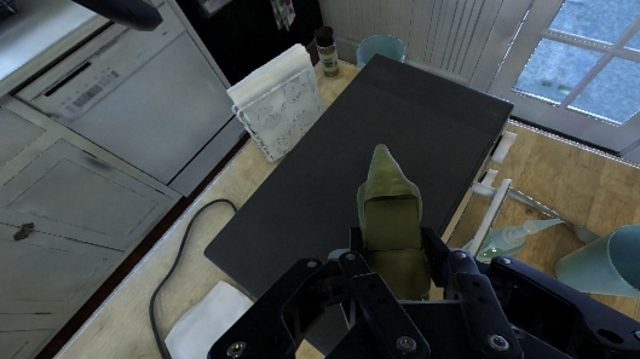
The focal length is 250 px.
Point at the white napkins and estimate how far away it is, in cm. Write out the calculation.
Location: (281, 109)
Edge pixels: (245, 128), (316, 81)
Size in the image = √((316 - 245)² + (128 - 81)²) = 85 px
Actual size ≈ 15.8 cm
Depth = focal length × actual size / size in the image = 250 × 15.8 / 85 = 46.5 cm
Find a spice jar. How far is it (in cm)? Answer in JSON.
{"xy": [323, 40], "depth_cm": 54.9}
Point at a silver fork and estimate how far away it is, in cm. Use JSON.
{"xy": [589, 236], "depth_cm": 43.3}
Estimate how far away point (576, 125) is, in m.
1.466
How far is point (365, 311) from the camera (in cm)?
8.3
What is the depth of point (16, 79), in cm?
76.0
